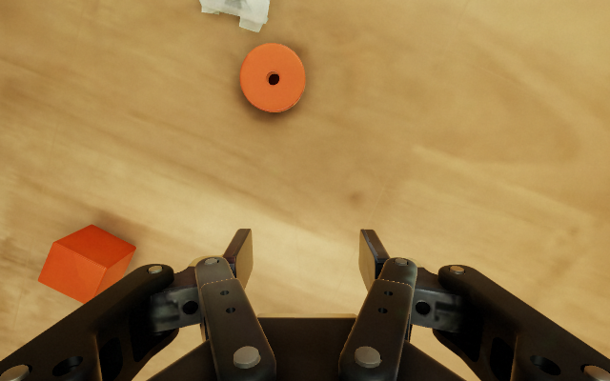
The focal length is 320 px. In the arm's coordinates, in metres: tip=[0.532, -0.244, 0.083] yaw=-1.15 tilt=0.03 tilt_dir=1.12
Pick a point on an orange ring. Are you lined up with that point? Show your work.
Orange ring: pixel (278, 55)
Spot straight below the gripper: (306, 221)
Offset right in the picture ≈ -0.016 m
Offset up in the picture ≈ 0.099 m
Picture right, in the arm's axes = (cos(yaw), sin(yaw)) = (cos(-1.15), sin(-1.15)) = (0.408, -0.913)
Picture up, in the arm's axes = (-sin(yaw), cos(yaw)) = (0.913, 0.408)
Move = offset right × picture right + offset up × picture up = -0.016 × (0.408, -0.913) + 0.099 × (0.913, 0.408) = (0.084, 0.055) m
Goal = tip + move = (0.532, -0.244) + (0.084, 0.055) = (0.616, -0.189) m
Length of the move = √(0.084² + 0.055²) = 0.100 m
Lined up (within 0.02 m)? 0.100 ≥ 0.02, so no
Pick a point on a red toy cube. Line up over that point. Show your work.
Red toy cube: pixel (104, 252)
Spot straight below the gripper: (306, 221)
Offset right in the picture ≈ -0.121 m
Offset up in the picture ≈ -0.013 m
Picture right, in the arm's axes = (cos(yaw), sin(yaw)) = (cos(-1.15), sin(-1.15)) = (0.408, -0.913)
Picture up, in the arm's axes = (-sin(yaw), cos(yaw)) = (0.913, 0.408)
Move = offset right × picture right + offset up × picture up = -0.121 × (0.408, -0.913) + (-0.013) × (0.913, 0.408) = (-0.061, 0.105) m
Goal = tip + move = (0.532, -0.244) + (-0.061, 0.105) = (0.471, -0.139) m
Length of the move = √((-0.061)² + 0.105²) = 0.121 m
Lined up before the move (within 0.02 m)? 0.121 ≥ 0.02, so no
